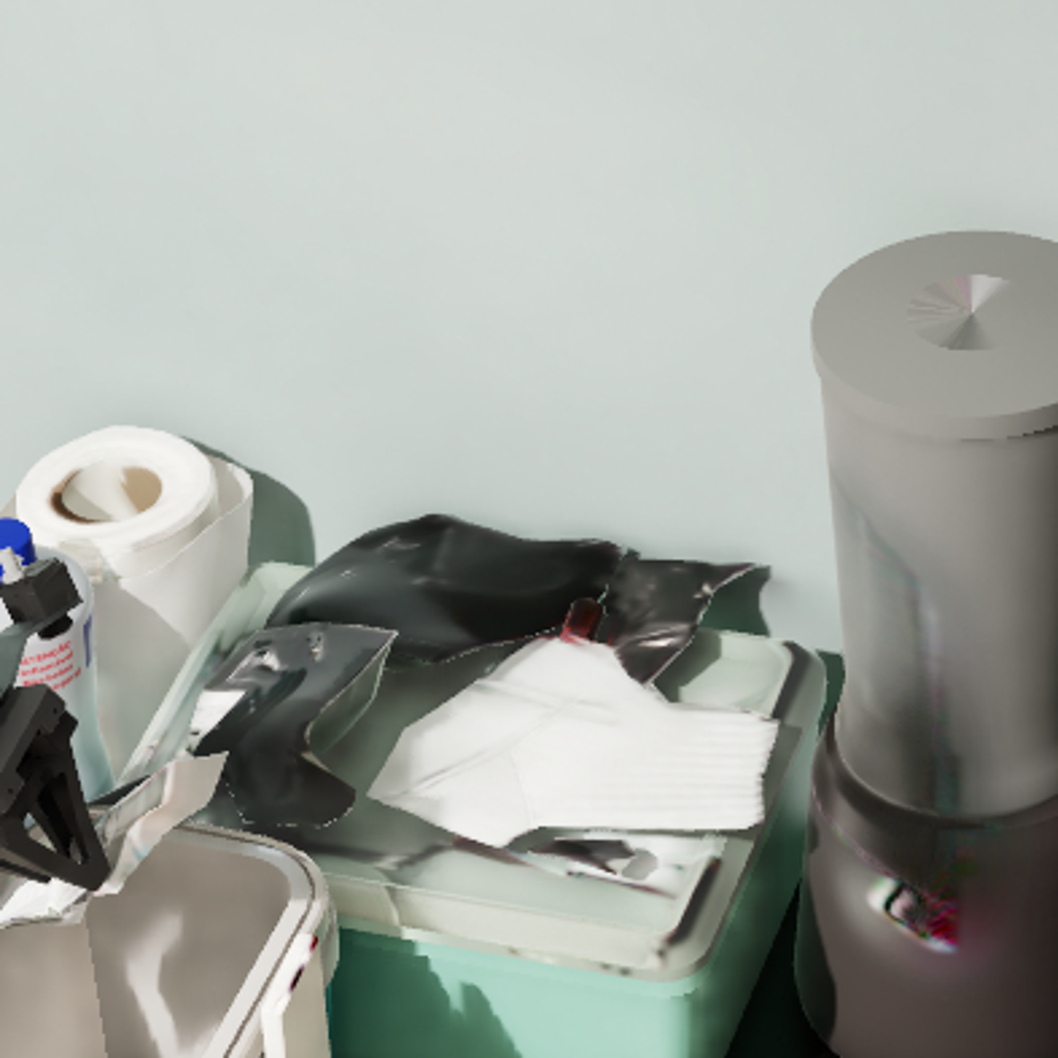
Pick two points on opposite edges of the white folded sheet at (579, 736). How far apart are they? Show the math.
Physical span ≈ 19.4 cm
Opposite edges: (393, 751), (777, 721)
Span in pixels = √((777 - 393)² + (751 - 721)²) = 385 px
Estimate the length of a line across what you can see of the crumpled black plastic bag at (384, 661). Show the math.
Physical span ≈ 26.1 cm
Opposite edges: (186, 747), (628, 557)
Span in pixels = √((628 - 186)² + (747 - 557)²) = 481 px
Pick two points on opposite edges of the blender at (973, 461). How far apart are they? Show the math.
Physical span ≈ 28.4 cm
Opposite edges: (973, 231), (973, 817)
Span in pixels = 817 - 231 = 586 px
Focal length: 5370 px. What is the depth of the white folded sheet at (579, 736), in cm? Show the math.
Distance from the camera = focal length × physical span / span in pixels = 5370 × 19.4 / 385 = 270.6 cm
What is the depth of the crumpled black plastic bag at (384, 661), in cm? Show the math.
Distance from the camera = focal length × physical span / span in pixels = 5370 × 26.1 / 481 = 291.4 cm
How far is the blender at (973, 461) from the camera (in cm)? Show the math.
Distance from the camera = focal length × physical span / span in pixels = 5370 × 28.4 / 586 = 260.3 cm
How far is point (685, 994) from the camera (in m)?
2.627
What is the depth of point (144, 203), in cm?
279.1
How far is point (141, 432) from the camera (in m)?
2.867
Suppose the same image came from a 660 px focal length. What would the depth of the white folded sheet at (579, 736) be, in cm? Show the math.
Distance from the camera = focal length × physical span / span in pixels = 660 × 19.4 / 385 = 33.3 cm
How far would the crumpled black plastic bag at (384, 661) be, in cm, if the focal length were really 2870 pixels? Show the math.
Distance from the camera = focal length × physical span / span in pixels = 2870 × 26.1 / 481 = 155.7 cm
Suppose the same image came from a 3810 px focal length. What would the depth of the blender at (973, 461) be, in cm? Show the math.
Distance from the camera = focal length × physical span / span in pixels = 3810 × 28.4 / 586 = 184.6 cm
